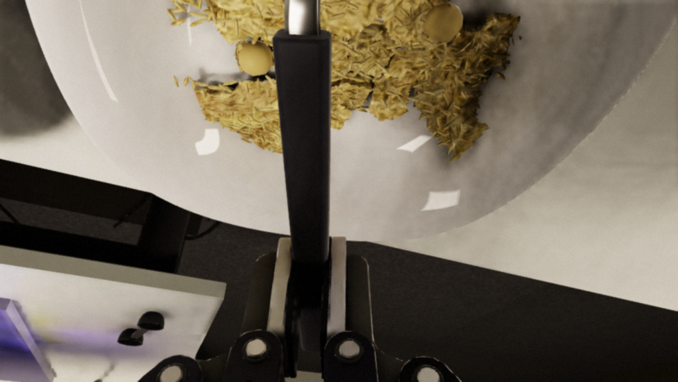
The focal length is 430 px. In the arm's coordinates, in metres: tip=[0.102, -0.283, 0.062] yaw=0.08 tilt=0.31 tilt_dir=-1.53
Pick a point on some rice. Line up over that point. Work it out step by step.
Rice: at (390, 95)
Spot straight below the gripper: (322, 89)
Gap right in the picture ≈ 0.031 m
Gap up in the picture ≈ -0.002 m
Picture right, in the arm's axes = (cos(yaw), sin(yaw)) = (cos(0.08), sin(0.08)) = (0.997, 0.080)
Picture up, in the arm's axes = (-sin(yaw), cos(yaw)) = (-0.080, 0.997)
Move = gap right × picture right + gap up × picture up = 0.031 × (0.997, 0.080) + (-0.002) × (-0.080, 0.997) = (0.031, 0.000) m
Target = tip + move = (0.102, -0.283) + (0.031, 0.000) = (0.133, -0.283) m
Distance to move = √(0.031² + 0.000²) = 0.031 m
Lined up already (within 0.02 m)? 0.031 ≥ 0.02, so no
